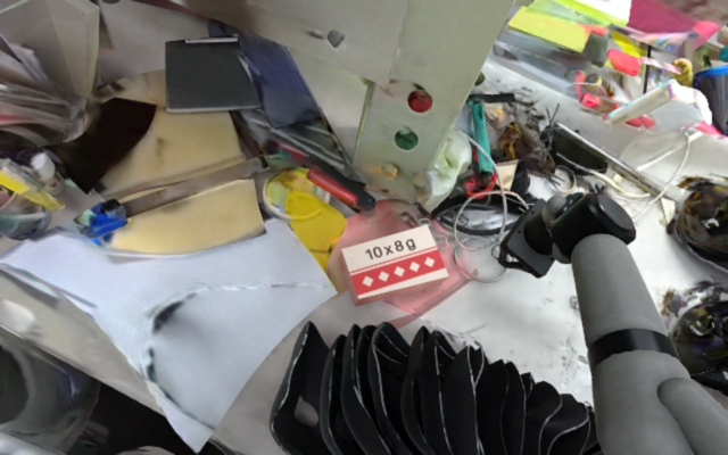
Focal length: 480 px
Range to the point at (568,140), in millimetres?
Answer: 875
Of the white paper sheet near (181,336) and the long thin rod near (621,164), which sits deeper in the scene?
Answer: long thin rod
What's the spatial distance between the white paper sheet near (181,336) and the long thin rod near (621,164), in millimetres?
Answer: 791
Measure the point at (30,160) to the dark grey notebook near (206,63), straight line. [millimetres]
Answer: 286
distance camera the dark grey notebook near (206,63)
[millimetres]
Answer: 758
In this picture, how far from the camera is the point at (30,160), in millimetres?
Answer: 655
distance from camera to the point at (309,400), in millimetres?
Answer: 611
